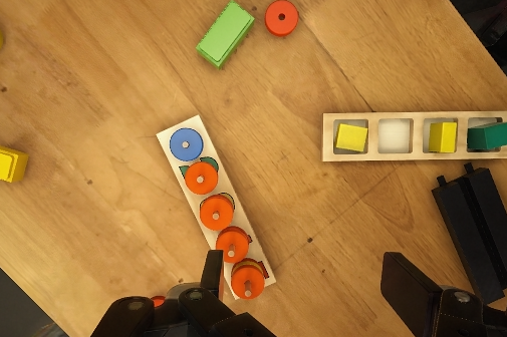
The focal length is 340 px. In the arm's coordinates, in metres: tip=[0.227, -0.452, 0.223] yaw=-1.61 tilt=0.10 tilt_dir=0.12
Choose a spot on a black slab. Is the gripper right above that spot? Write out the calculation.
Black slab: at (490, 263)
Going straight down, the gripper lands at: (264, 190)
Error right in the picture ≈ 0.264 m
Error up in the picture ≈ -0.079 m
Picture right, in the arm's axes = (cos(yaw), sin(yaw)) = (cos(-1.61), sin(-1.61)) = (-0.039, -0.999)
Picture up, in the arm's axes = (-sin(yaw), cos(yaw)) = (0.999, -0.039)
Move = error right × picture right + error up × picture up = 0.264 × (-0.039, -0.999) + (-0.079) × (0.999, -0.039) = (-0.089, -0.261) m
Goal = tip + move = (0.227, -0.452) + (-0.089, -0.261) = (0.138, -0.713) m
Length of the move = √((-0.089)² + (-0.261)²) = 0.276 m
Lined up (within 0.02 m)? 0.276 ≥ 0.02, so no
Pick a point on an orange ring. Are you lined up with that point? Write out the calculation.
Orange ring: at (192, 172)
Going straight down, the gripper lands at: (264, 190)
Error right in the picture ≈ -0.082 m
Error up in the picture ≈ 0.023 m
Picture right, in the arm's axes = (cos(yaw), sin(yaw)) = (cos(-1.61), sin(-1.61)) = (-0.039, -0.999)
Picture up, in the arm's axes = (-sin(yaw), cos(yaw)) = (0.999, -0.039)
Move = error right × picture right + error up × picture up = -0.082 × (-0.039, -0.999) + 0.023 × (0.999, -0.039) = (0.026, 0.081) m
Goal = tip + move = (0.227, -0.452) + (0.026, 0.081) = (0.253, -0.371) m
Length of the move = √(0.026² + 0.081²) = 0.085 m
Lined up (within 0.02 m)? 0.085 ≥ 0.02, so no
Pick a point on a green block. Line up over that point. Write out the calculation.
Green block: at (477, 139)
Going straight down, the gripper lands at: (264, 190)
Error right in the picture ≈ 0.231 m
Error up in the picture ≈ 0.064 m
Picture right, in the arm's axes = (cos(yaw), sin(yaw)) = (cos(-1.61), sin(-1.61)) = (-0.039, -0.999)
Picture up, in the arm's axes = (-sin(yaw), cos(yaw)) = (0.999, -0.039)
Move = error right × picture right + error up × picture up = 0.231 × (-0.039, -0.999) + 0.064 × (0.999, -0.039) = (0.055, -0.233) m
Goal = tip + move = (0.227, -0.452) + (0.055, -0.233) = (0.282, -0.685) m
Length of the move = √(0.055² + (-0.233)²) = 0.239 m
Lined up before moving (within 0.02 m)? 0.239 ≥ 0.02, so no
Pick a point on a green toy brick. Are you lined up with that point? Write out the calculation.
Green toy brick: at (218, 48)
Going straight down, the gripper lands at: (264, 190)
Error right in the picture ≈ -0.054 m
Error up in the picture ≈ 0.155 m
Picture right, in the arm's axes = (cos(yaw), sin(yaw)) = (cos(-1.61), sin(-1.61)) = (-0.039, -0.999)
Picture up, in the arm's axes = (-sin(yaw), cos(yaw)) = (0.999, -0.039)
Move = error right × picture right + error up × picture up = -0.054 × (-0.039, -0.999) + 0.155 × (0.999, -0.039) = (0.157, 0.048) m
Goal = tip + move = (0.227, -0.452) + (0.157, 0.048) = (0.384, -0.404) m
Length of the move = √(0.157² + 0.048²) = 0.164 m
Lined up (within 0.02 m)? 0.164 ≥ 0.02, so no
